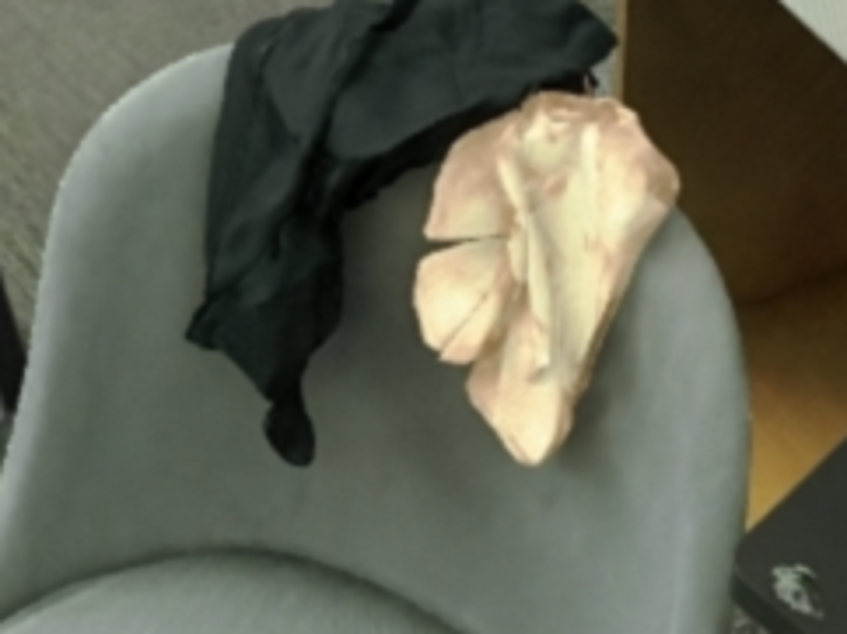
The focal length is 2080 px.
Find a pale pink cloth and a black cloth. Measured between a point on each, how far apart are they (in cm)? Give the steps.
Pale pink cloth: at (600, 166), depth ≈ 103.5 cm
Black cloth: at (334, 131), depth ≈ 106.1 cm
Offset across the image ≈ 13.7 cm
Depth offset = 106.1 − 103.5 = 2.6 cm
Straight-line distance = √(offset across the image² + depth offset²) = √(13.7² + 2.6²) = 13.9 cm
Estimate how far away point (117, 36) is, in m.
2.240
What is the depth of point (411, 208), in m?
1.122
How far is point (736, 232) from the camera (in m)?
1.914
